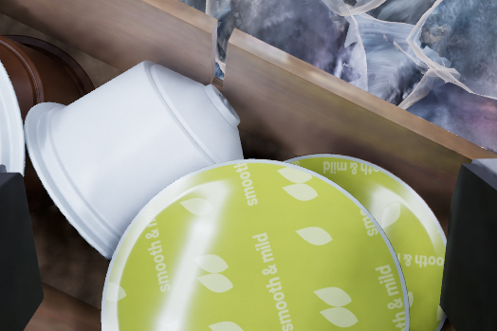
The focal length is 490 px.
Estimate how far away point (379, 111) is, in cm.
8.6
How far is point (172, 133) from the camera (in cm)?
9.8
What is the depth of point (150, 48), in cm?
11.2
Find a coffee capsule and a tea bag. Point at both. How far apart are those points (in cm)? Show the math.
Coffee capsule: pixel (287, 303), depth ≈ 8.6 cm
Tea bag: pixel (487, 16), depth ≈ 9.9 cm
Difference across the image ≈ 6.9 cm
Depth difference = 9.9 - 8.6 = 1.3 cm
Distance = sqrt(difference across the image^2 + depth difference^2) = sqrt(6.9^2 + 1.3^2) = 7.0 cm
